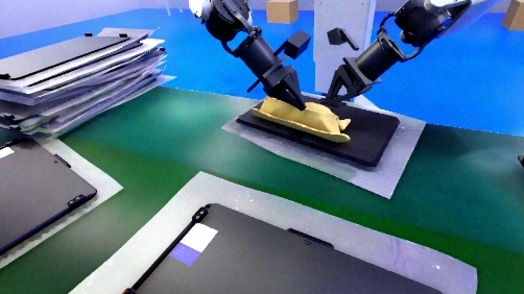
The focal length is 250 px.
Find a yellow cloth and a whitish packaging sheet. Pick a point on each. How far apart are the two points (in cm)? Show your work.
Yellow cloth: pixel (306, 119), depth ≈ 52.9 cm
Whitish packaging sheet: pixel (161, 79), depth ≈ 88.2 cm
Difference across the image ≈ 50.2 cm
Depth difference = 88.2 - 52.9 = 35.3 cm
Total distance = √(difference across the image² + depth difference²) = √(50.2² + 35.3²) = 61.4 cm
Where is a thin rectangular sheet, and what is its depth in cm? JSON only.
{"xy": [400, 143], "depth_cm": 52.5}
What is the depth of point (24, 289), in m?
0.324
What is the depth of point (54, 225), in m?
0.397
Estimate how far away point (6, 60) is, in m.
0.645
